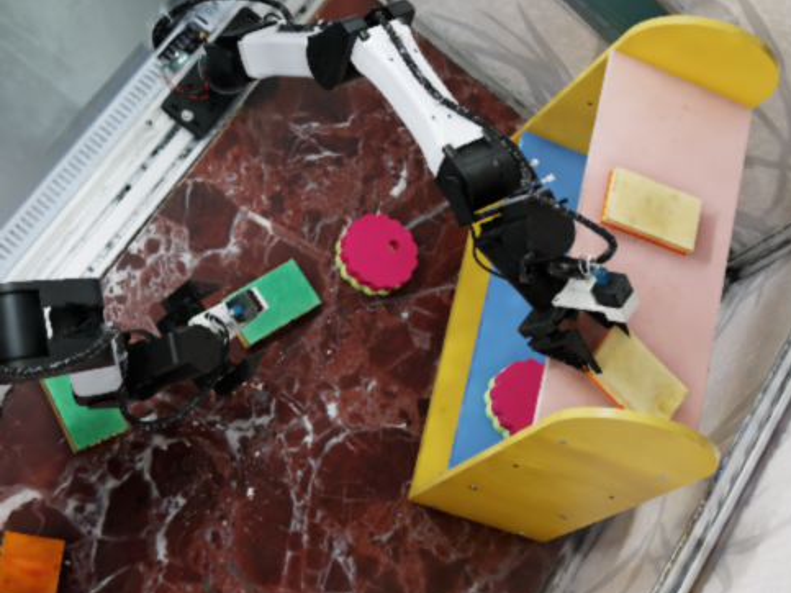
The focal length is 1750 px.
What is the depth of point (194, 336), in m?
1.997
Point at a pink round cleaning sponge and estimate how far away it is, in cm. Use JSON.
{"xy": [390, 251], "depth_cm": 234.1}
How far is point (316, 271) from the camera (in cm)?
233.0
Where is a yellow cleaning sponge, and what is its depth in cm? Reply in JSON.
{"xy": [626, 361], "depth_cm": 196.8}
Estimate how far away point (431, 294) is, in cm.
239.0
